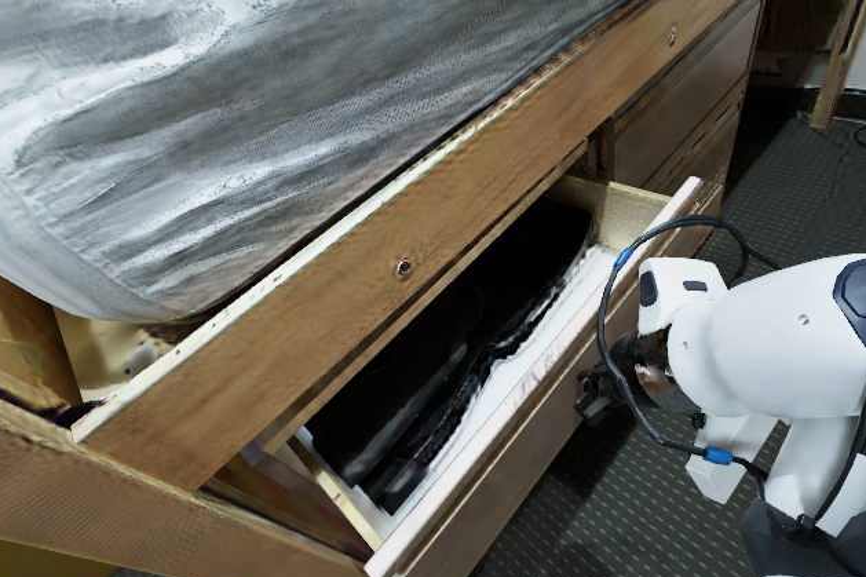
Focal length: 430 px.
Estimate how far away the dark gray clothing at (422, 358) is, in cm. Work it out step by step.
Real size ≈ 29.8 cm
Edge pixels: (329, 466), (481, 291)
Apparent size = √((481 − 329)² + (466 − 291)²) = 232 px
Depth = focal length × real size / apparent size = 430 × 29.8 / 232 = 55.2 cm
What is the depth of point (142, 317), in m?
0.317
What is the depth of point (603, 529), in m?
1.001
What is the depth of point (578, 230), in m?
0.747
